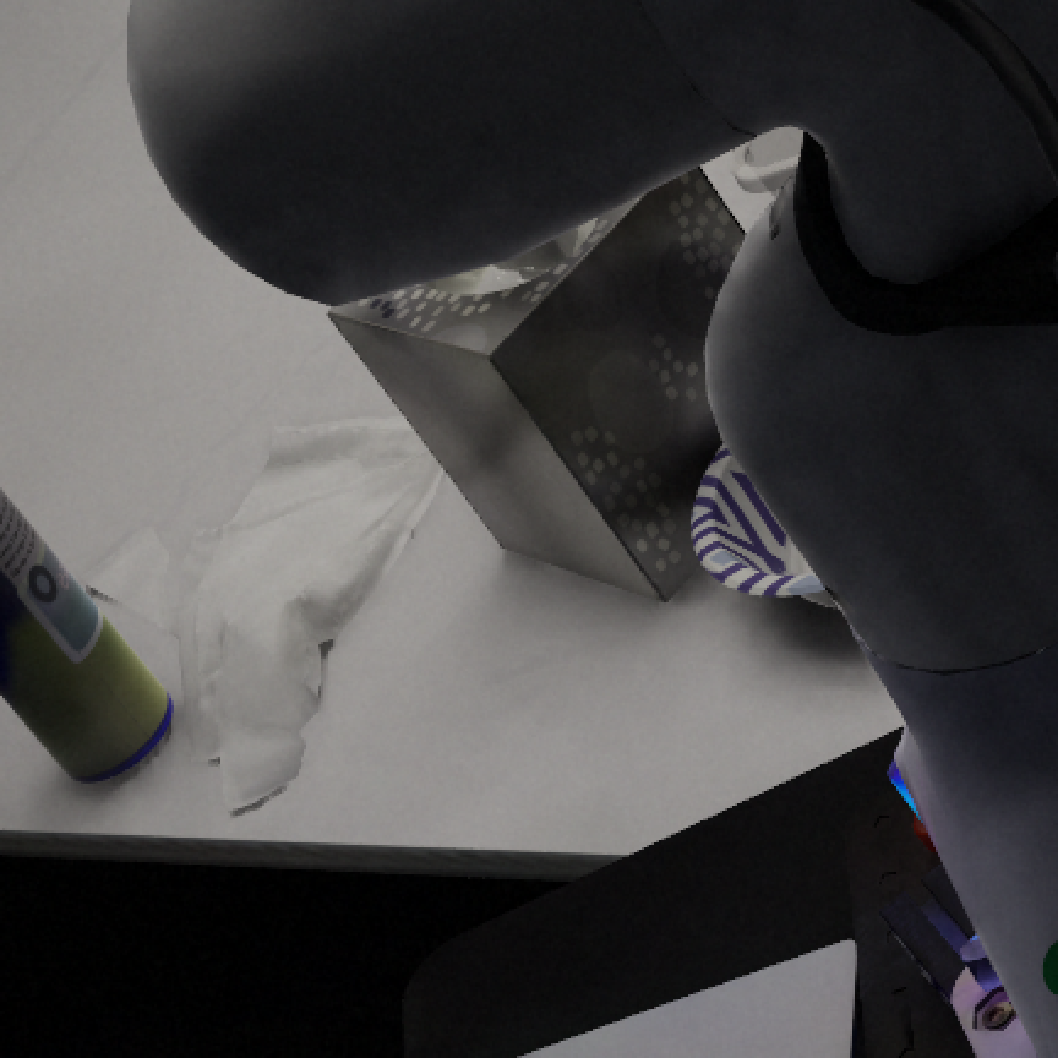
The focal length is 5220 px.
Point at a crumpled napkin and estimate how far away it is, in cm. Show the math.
Pixel: (336, 544)
Edge pixels: (181, 681), (438, 486)
Size in the image = sqrt((438 - 181)**2 + (681 - 486)**2) = 323 px
True size ~ 12.8 cm
Depth = focal length * true size / size in the image = 5220 * 12.8 / 323 = 206.9 cm
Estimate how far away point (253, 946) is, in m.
3.20
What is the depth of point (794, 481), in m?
1.23
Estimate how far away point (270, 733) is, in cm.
202.3
